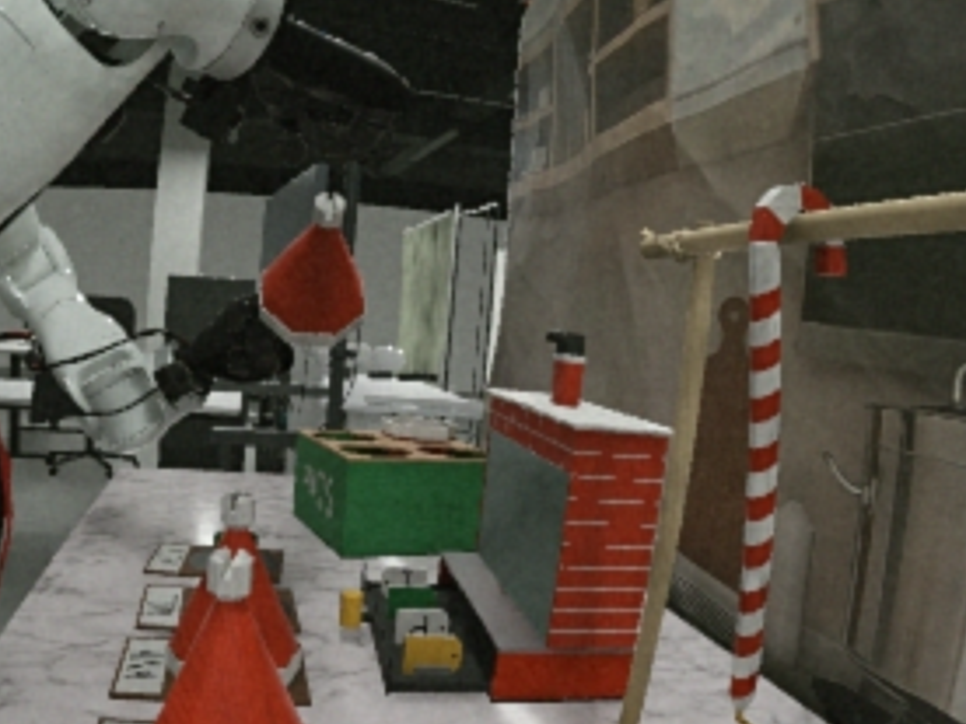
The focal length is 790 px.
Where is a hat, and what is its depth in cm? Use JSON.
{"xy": [327, 306], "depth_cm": 73.1}
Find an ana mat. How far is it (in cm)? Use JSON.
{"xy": [148, 652], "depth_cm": 64.2}
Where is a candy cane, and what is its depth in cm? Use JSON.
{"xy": [799, 197], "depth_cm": 32.2}
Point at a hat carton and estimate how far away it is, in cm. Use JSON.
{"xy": [442, 505], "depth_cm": 101.1}
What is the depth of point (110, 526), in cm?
102.3
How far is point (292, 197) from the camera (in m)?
1.550
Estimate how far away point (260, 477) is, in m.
1.426
